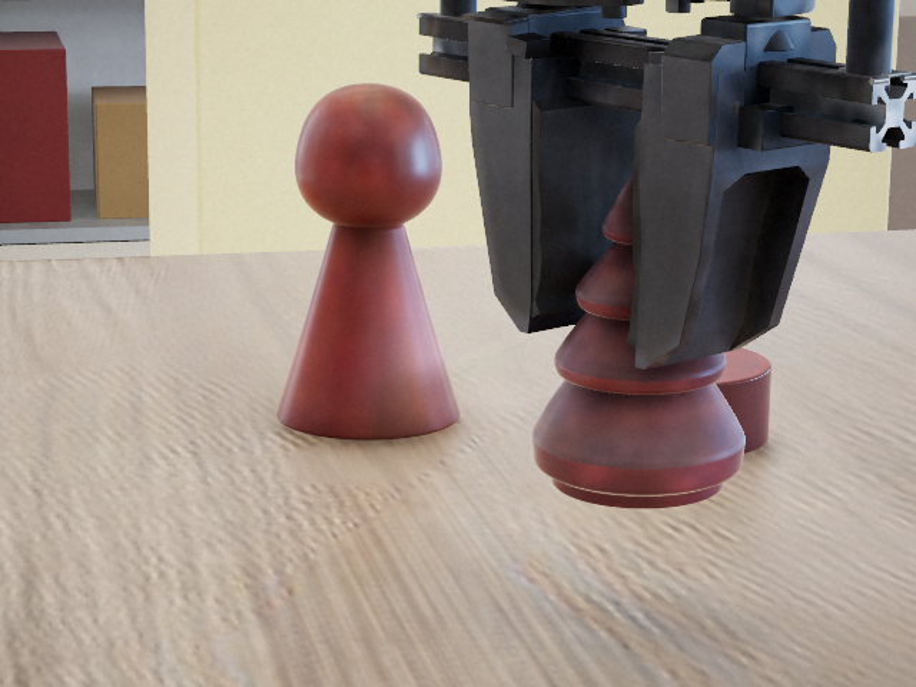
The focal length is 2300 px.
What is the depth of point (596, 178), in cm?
37.3
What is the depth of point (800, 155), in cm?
34.5
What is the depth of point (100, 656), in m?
0.358
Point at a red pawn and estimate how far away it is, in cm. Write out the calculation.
Pixel: (369, 384)
Edge pixels: (368, 83), (368, 440)
Size in the image = 440 - 83 = 357 px
Actual size ~ 7.4 cm
Distance = focal length * actual size / size in the image = 2300 * 7.4 / 357 = 47.7 cm
